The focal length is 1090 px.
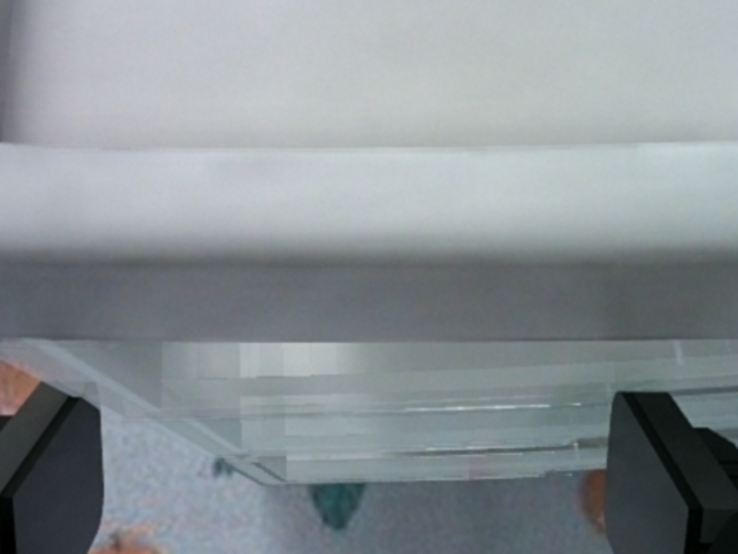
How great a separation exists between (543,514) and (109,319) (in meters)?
0.203

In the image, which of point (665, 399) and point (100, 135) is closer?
point (100, 135)

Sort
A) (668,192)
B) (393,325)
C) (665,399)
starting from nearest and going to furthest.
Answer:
(668,192) < (393,325) < (665,399)

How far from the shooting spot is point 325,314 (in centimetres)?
9.5

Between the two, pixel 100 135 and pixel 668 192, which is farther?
pixel 100 135

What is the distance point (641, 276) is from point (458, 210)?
0.051ft

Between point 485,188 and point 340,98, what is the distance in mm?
28

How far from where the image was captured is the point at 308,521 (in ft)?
0.936

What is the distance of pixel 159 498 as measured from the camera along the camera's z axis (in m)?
0.290

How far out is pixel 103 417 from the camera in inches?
11.70

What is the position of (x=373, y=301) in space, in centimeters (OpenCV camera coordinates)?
(0.0, 0.2, 9.0)

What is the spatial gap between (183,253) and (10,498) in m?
0.048

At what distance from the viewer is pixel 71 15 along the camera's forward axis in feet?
0.351

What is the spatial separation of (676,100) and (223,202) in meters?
0.045

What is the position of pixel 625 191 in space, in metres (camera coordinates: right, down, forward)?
(0.018, -0.006, 0.078)

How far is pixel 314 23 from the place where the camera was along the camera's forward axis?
0.105 m

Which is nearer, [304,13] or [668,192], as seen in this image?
[668,192]

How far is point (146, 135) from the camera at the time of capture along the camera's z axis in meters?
0.103

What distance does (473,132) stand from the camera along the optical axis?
10.1cm

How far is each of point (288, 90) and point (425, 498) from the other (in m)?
0.198

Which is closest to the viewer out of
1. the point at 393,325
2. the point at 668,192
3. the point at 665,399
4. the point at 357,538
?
the point at 668,192

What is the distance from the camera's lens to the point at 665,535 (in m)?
0.123

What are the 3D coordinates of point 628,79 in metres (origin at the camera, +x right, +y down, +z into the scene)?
(0.024, -0.018, 0.101)
